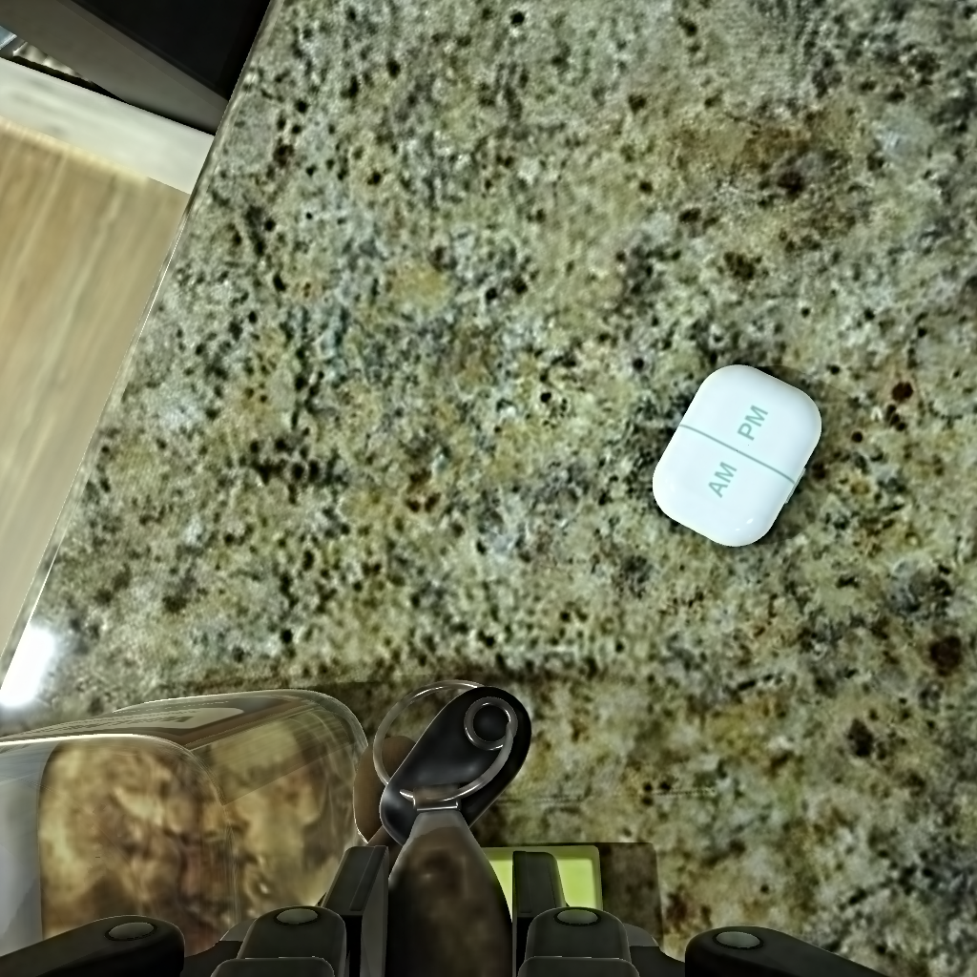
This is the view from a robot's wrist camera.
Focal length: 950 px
how far left or right do the fingers have to go to be in line with the white case located at <759, 444>
Report lengths in centimeters. Use signs: + is right.
Answer:
9.9
How deep is the white case located at <759, 444> relative to the fingertips, in the gripper's pointing direction? Report lengths in centimeters.
Answer:
15.5
wrist view, fingers at the white case located at <759, 444>, up or down?
Answer:
up
